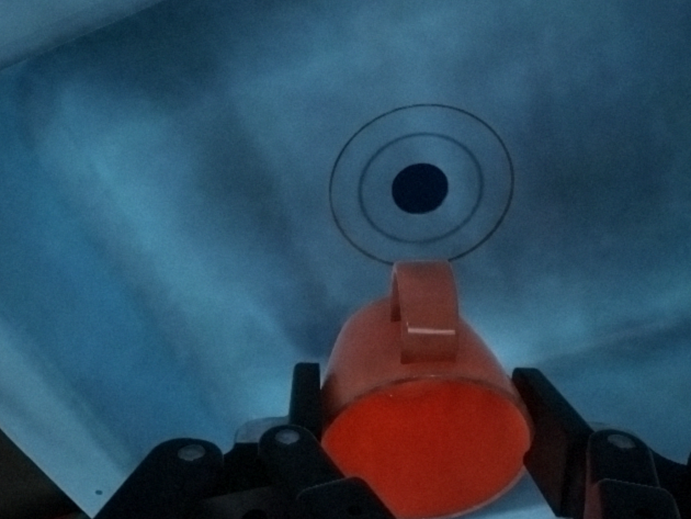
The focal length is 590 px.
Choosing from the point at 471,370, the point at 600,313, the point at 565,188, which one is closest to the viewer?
the point at 471,370

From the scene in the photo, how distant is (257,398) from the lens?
23.7cm

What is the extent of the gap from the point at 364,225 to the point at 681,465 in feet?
0.364

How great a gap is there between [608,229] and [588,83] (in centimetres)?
5.1

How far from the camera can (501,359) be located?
8.94 inches

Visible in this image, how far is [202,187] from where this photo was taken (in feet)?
0.609

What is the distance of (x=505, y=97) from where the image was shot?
0.173 metres

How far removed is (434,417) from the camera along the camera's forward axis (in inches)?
7.46

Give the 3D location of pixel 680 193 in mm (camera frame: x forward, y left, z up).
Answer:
(190, -106, 21)

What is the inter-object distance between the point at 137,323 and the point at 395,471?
0.096 metres

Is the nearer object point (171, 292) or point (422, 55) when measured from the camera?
point (422, 55)

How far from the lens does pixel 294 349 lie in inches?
8.81

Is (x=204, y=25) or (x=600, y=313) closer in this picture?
(x=204, y=25)

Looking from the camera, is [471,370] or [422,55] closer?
[471,370]

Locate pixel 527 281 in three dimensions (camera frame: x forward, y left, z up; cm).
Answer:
(20.9, -6.4, -0.8)

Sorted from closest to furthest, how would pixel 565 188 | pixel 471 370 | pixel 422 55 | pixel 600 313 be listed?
pixel 471 370 < pixel 422 55 < pixel 565 188 < pixel 600 313

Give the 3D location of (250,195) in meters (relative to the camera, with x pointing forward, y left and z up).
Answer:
(0.188, 0.030, 0.020)

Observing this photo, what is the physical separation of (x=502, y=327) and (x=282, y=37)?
0.127 m

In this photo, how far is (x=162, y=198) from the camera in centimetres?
18.7

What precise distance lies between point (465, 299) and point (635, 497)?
0.118 metres

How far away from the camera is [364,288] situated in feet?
0.688

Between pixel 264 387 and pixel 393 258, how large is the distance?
0.250 ft

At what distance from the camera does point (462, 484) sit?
17.1 cm
